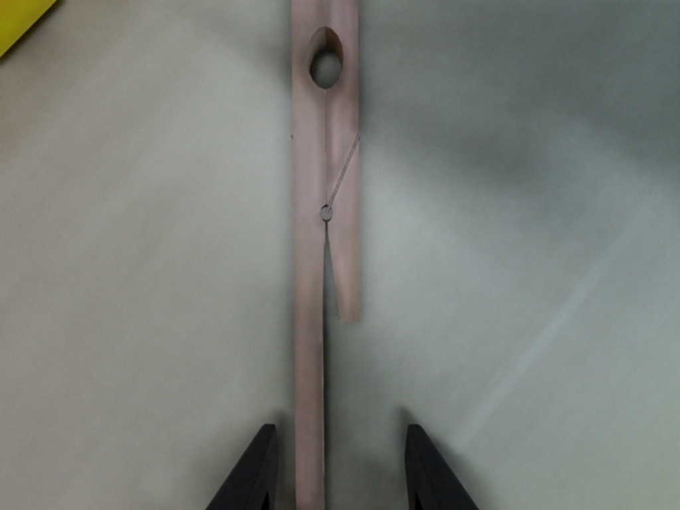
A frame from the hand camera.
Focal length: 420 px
[INFO] Euclidean distance the wooden test tube holder near (324, 135) to the surface at (405, 166): 0.027 m.
[INFO] depth reading for the wooden test tube holder near (324, 135): 0.110 m.
[INFO] the surface at (168, 459) range from camera: 0.123 m.
[INFO] the surface at (217, 479) camera distance: 0.123 m.
[INFO] depth reading for the surface at (31, 231): 0.122 m.
[INFO] the surface at (459, 308) to the surface at (168, 459) straight line: 0.097 m.
[INFO] sensor-to-surface at (604, 337) distance: 0.124 m.
[INFO] depth at the surface at (405, 166): 0.122 m.
